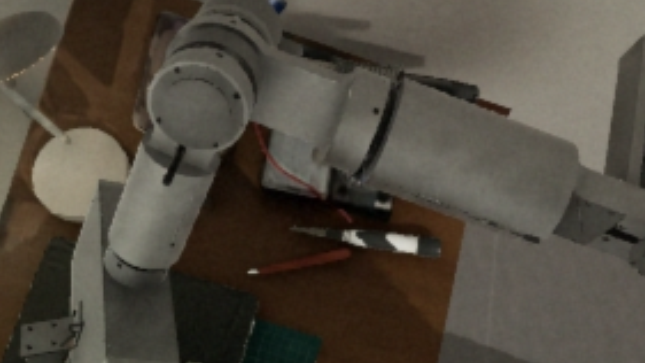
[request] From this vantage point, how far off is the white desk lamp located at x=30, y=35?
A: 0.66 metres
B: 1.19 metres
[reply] A: 0.66 metres
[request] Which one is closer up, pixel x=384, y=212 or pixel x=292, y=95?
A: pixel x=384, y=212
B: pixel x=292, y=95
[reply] B: pixel x=292, y=95
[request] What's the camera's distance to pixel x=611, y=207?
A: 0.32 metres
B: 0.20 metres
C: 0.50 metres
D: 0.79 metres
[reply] C: 0.50 metres
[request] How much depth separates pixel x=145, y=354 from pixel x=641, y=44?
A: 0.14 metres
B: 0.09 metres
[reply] B: 0.09 metres
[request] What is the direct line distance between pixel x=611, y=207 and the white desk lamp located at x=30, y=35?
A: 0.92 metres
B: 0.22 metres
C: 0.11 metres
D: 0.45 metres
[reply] D: 0.45 metres
